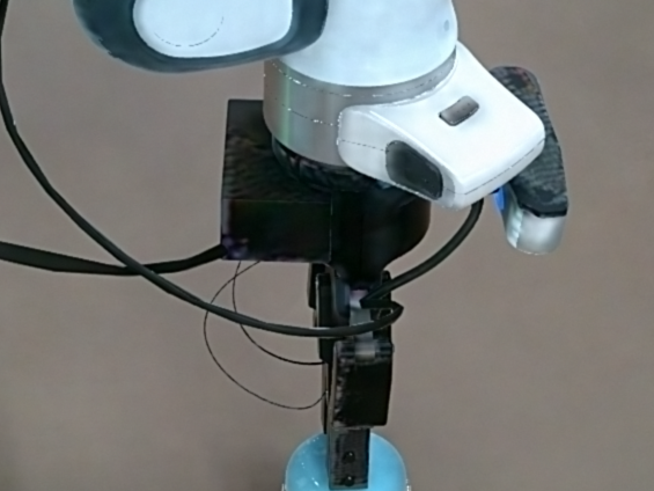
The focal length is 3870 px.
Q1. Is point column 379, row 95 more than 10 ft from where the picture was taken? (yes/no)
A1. No

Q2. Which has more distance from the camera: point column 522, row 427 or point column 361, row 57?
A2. Point column 522, row 427

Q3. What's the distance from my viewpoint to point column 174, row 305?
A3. 6.9 ft

